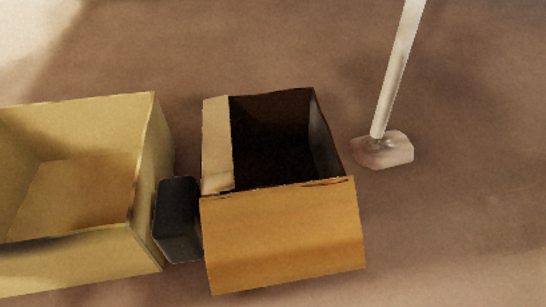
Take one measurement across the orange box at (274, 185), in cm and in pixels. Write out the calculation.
Actual span ≈ 39.3 cm
Edge pixels: (260, 93), (289, 281)
Span in pixels = √((289 − 260)² + (281 − 93)²) = 190 px
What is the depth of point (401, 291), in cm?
57.5
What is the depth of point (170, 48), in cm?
116.3
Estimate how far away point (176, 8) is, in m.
1.397
